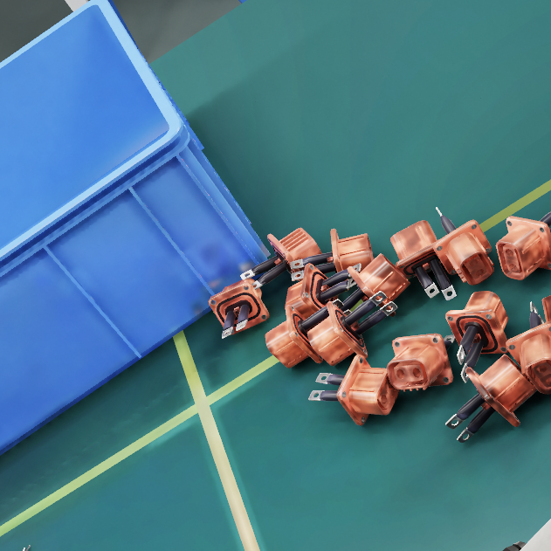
the point at (x=534, y=229) vs the point at (x=526, y=74) nearer: the point at (x=534, y=229)
the connector @ (x=287, y=251) vs the point at (x=272, y=103) nearer: the connector @ (x=287, y=251)
the point at (x=170, y=142) distance from viewpoint: 43.2 inches
distance camera to the point at (x=189, y=227): 45.3 inches
the point at (x=242, y=316) range from camera: 44.4 inches
the point at (x=489, y=137) depth: 46.3 inches
